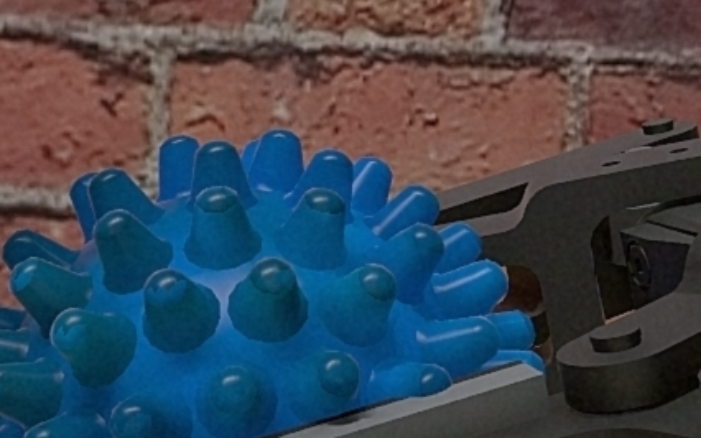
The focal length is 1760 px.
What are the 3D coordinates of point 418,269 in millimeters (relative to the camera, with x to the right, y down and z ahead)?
(7, 5, 180)

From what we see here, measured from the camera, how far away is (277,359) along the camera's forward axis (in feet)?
0.561

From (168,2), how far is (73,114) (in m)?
0.061

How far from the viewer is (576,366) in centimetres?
16.5

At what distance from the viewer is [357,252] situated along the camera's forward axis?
18.2 cm

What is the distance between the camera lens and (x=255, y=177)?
193 millimetres

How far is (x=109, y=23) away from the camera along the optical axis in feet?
2.394

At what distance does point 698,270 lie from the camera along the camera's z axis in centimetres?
18.2

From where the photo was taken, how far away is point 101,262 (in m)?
0.178

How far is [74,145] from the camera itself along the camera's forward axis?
2.393 feet

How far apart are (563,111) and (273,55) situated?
13.7cm

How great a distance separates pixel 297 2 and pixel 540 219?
533mm

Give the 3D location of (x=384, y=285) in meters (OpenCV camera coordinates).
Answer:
(0.003, 0.006, 0.171)
